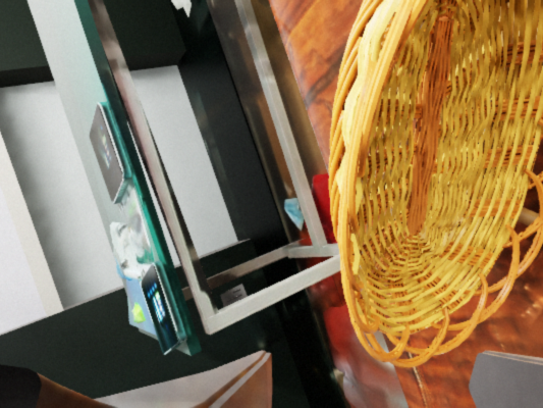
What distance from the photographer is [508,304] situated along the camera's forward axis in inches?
11.06

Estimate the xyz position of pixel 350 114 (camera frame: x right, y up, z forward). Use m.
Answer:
(0.028, 0.031, 0.149)

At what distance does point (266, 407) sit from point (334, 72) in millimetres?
313

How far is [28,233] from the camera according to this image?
5.692ft

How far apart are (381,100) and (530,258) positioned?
0.135 meters

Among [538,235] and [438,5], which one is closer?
[438,5]

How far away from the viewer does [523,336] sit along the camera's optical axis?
0.278m

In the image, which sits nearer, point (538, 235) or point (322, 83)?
point (538, 235)

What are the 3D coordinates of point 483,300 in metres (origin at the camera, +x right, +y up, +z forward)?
(0.118, -0.054, 0.237)

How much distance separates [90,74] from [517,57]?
1.038 meters

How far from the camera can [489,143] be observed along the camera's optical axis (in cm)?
22.7

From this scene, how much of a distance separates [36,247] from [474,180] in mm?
1829

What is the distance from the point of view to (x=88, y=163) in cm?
144.0

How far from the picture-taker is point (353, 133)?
0.134 meters

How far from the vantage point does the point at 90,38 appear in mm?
984

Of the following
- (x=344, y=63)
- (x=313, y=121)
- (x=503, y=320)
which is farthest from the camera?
(x=313, y=121)

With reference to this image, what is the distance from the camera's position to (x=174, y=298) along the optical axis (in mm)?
1027
